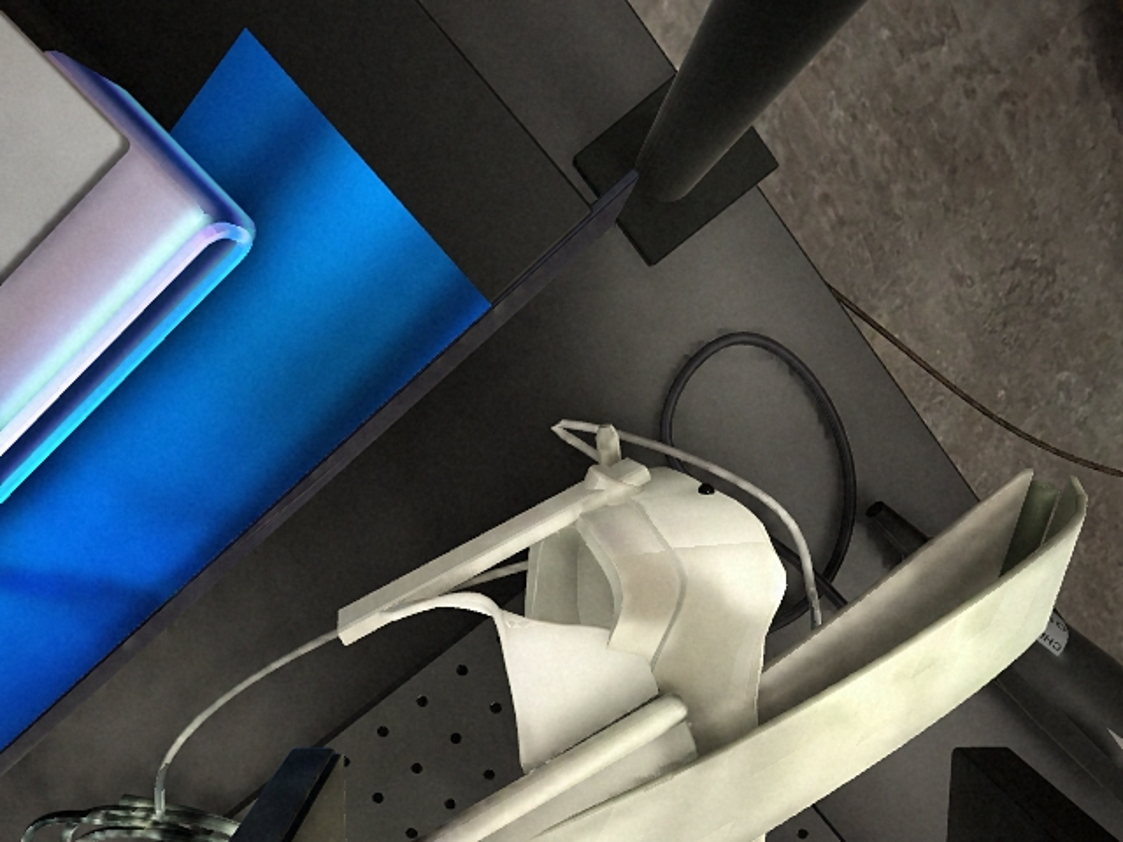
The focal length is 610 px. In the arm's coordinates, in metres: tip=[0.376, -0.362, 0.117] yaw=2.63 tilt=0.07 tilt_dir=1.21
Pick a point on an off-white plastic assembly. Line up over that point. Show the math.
Off-white plastic assembly: at (595, 649)
Spot straight below the gripper: (597, 547)
Offset right in the image ≈ -0.001 m
Offset up in the image ≈ -0.033 m
Image right, in the arm's axes = (cos(yaw), sin(yaw)) = (cos(2.63), sin(2.63)) = (-0.872, 0.490)
Image up, in the arm's axes = (-sin(yaw), cos(yaw)) = (-0.490, -0.872)
Move = offset right × image right + offset up × image up = -0.001 × (-0.872, 0.490) + (-0.033) × (-0.490, -0.872) = (0.017, 0.028) m
Goal = tip + move = (0.376, -0.362) + (0.017, 0.028) = (0.393, -0.334) m
Distance to move = √(0.017² + 0.028²) = 0.033 m
Lined up before moving (within 0.02 m)? 0.033 ≥ 0.02, so no
